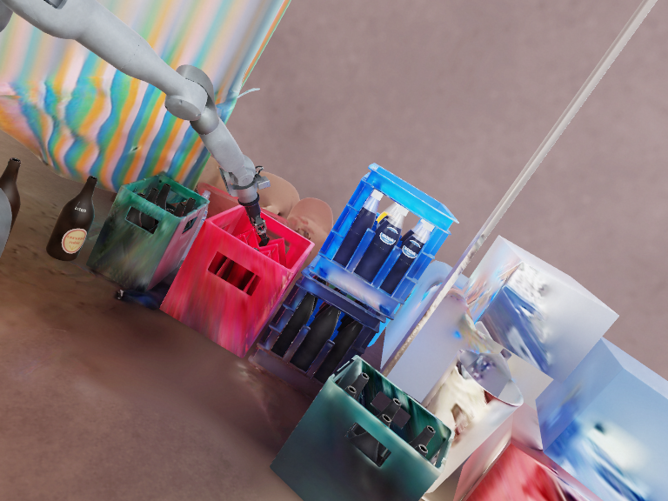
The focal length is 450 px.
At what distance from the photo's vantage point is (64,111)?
1454 millimetres

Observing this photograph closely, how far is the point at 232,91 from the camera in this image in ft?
4.79

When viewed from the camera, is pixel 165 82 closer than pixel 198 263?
Yes

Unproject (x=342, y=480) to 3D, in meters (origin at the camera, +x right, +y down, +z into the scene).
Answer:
(0.019, 0.533, 1.039)

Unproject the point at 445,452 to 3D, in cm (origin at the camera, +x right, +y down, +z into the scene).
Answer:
(25.7, 46.4, 103.0)

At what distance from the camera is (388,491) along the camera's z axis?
99.8cm

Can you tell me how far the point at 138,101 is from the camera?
1.44 meters

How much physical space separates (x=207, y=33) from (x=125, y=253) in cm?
72.5

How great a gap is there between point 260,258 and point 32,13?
2.570 feet

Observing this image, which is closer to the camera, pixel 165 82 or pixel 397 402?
pixel 165 82

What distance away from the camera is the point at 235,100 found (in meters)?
1.48

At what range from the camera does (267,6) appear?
4.495 feet

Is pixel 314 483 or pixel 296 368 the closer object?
pixel 314 483

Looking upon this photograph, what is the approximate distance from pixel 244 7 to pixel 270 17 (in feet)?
0.27

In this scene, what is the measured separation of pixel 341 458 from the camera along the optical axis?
1.04 meters

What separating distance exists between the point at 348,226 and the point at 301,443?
0.60 meters

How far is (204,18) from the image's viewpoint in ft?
4.43

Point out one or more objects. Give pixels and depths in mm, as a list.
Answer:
- green crate [136,250]: 1406 mm
- blue plastic crate [444,219]: 1292 mm
- red plastic crate [233,277]: 1504 mm
